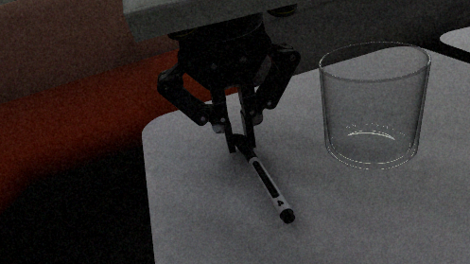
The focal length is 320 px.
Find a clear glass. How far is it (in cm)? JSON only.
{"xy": [357, 125], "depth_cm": 25.3}
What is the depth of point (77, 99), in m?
1.097
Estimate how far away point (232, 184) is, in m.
0.298
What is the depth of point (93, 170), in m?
1.538
